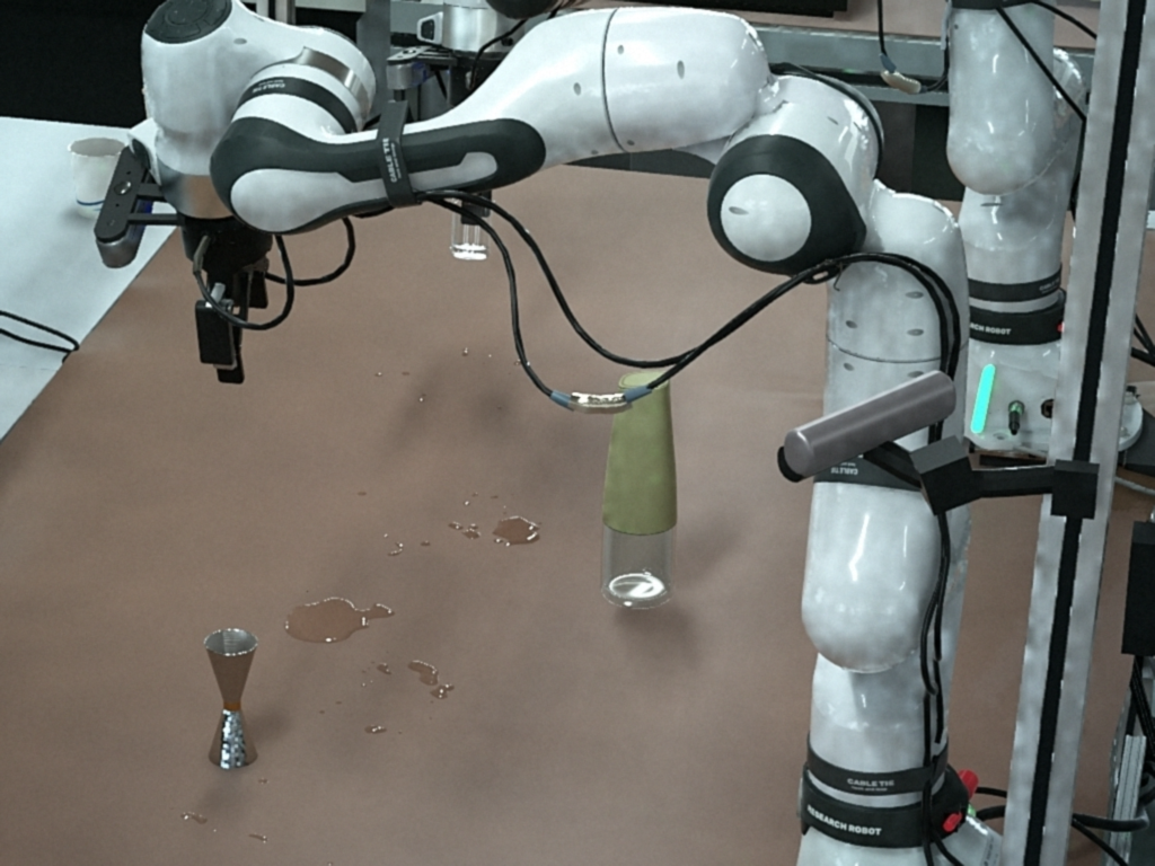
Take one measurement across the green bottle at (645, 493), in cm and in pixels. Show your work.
Actual span: about 7.0 cm
Endpoints: (603, 492), (676, 494)
Span in the image = sqrt((676 - 603)^2 + (494 - 492)^2) = 73 px
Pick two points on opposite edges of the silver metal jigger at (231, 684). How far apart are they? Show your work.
Actual span: about 12.4 cm
Endpoints: (231, 629), (231, 767)
Span in the image = 767 - 629 = 138 px
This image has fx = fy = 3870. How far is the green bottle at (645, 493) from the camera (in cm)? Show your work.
Depth = focal length * actual span / span in the image = 3870 * 7.0 / 73 = 371.1 cm
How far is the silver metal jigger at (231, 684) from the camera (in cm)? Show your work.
Depth = focal length * actual span / span in the image = 3870 * 12.4 / 138 = 347.7 cm
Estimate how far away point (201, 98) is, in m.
3.00
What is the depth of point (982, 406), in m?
4.05
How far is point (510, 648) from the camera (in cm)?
367.2
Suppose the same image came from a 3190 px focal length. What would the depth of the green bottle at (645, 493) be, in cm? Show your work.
Depth = focal length * actual span / span in the image = 3190 * 7.0 / 73 = 305.9 cm
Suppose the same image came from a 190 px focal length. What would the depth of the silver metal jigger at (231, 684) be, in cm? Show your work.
Depth = focal length * actual span / span in the image = 190 * 12.4 / 138 = 17.1 cm
